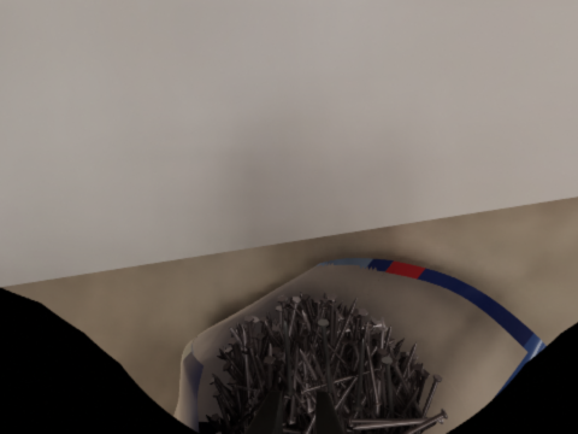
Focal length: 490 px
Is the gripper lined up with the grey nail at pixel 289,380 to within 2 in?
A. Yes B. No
A.
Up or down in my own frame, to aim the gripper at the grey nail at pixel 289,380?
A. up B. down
B.
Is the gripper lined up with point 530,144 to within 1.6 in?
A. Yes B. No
B.
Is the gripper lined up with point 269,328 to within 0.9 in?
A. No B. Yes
B.
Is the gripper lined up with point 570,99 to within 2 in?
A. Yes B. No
B.
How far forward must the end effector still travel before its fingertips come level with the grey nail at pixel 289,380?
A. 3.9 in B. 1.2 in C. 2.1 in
B.
